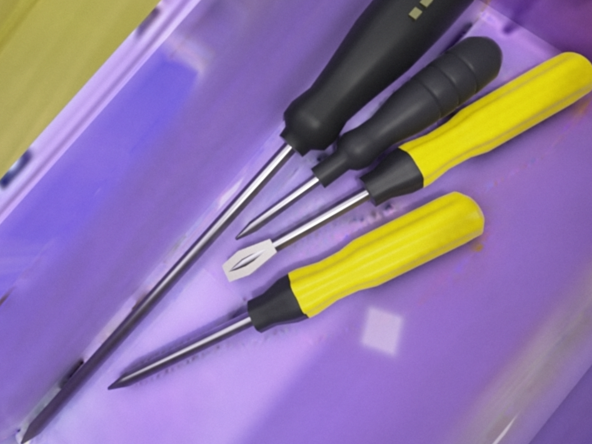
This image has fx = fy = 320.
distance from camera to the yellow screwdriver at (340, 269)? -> 4.2 inches
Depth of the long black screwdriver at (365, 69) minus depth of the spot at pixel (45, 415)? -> -0.8 inches
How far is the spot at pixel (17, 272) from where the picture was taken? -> 3.0 inches
